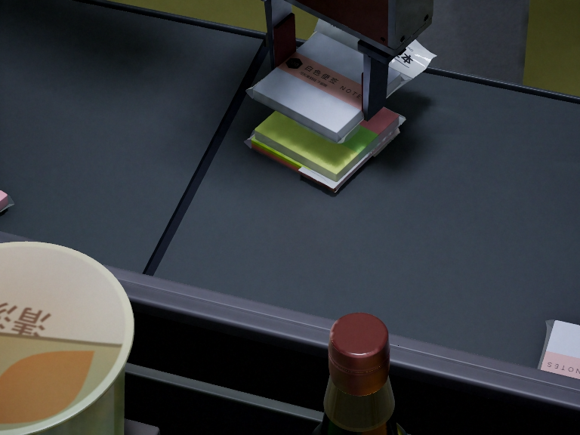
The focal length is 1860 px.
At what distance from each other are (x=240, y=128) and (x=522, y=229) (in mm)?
231

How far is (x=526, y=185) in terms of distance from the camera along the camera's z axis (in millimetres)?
1361

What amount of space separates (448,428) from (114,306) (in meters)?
0.25

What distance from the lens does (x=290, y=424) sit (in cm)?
110.4

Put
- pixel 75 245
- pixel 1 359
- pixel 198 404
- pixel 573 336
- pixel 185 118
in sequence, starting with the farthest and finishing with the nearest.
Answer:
pixel 185 118
pixel 75 245
pixel 573 336
pixel 198 404
pixel 1 359

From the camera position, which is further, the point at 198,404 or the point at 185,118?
the point at 185,118

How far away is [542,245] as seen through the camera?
132.0cm

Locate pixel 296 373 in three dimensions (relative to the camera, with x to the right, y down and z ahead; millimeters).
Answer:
(4, 99, 1179)

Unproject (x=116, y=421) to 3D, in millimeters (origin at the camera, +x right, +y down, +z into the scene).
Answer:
(-98, 115, 1053)

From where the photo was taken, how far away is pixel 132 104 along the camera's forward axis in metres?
1.43

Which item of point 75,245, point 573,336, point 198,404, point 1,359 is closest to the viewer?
point 1,359

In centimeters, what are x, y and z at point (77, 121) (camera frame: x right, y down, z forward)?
(-16.2, -7.3, 142.1)

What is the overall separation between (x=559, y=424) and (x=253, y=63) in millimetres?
460

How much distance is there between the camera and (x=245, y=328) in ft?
3.77

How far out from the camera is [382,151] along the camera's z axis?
139.0 centimetres

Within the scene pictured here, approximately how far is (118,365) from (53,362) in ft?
0.12

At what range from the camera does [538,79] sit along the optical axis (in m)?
3.14

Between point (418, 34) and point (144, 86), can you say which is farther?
point (144, 86)

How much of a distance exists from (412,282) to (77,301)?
1.079 feet

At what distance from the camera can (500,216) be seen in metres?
1.34

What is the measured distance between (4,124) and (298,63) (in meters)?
0.23

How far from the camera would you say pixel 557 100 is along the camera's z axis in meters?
1.42

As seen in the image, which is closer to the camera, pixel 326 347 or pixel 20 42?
pixel 326 347
